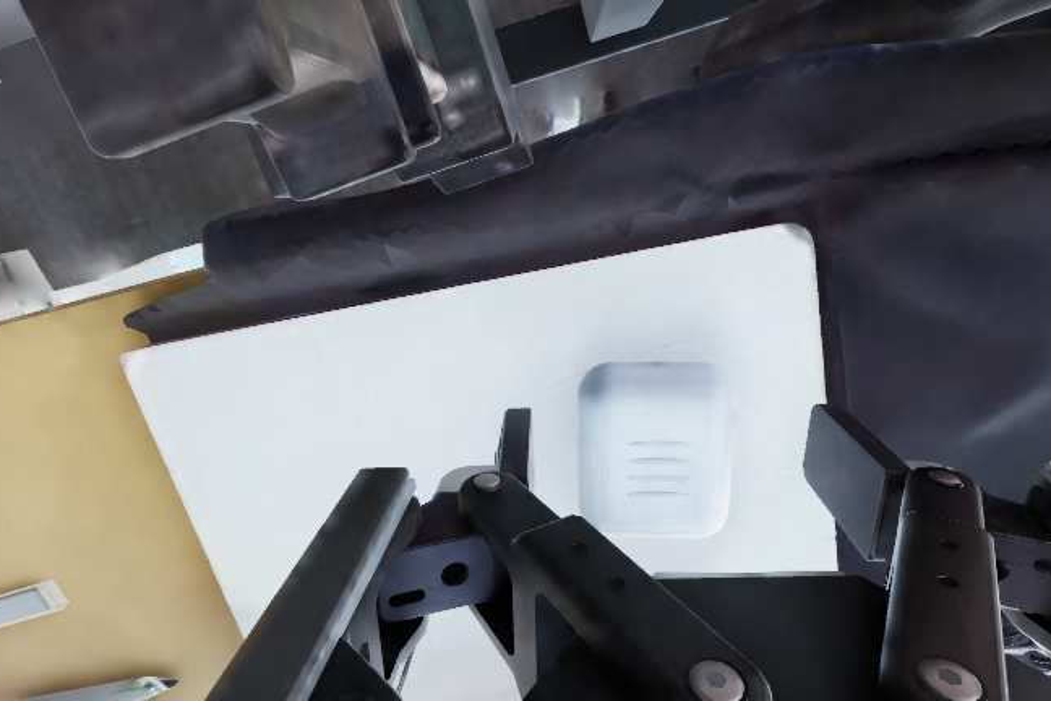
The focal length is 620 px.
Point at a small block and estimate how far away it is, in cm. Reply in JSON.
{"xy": [654, 422], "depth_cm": 15.9}
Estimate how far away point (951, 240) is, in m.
0.158
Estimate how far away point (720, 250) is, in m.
0.165
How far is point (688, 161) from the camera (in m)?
0.149
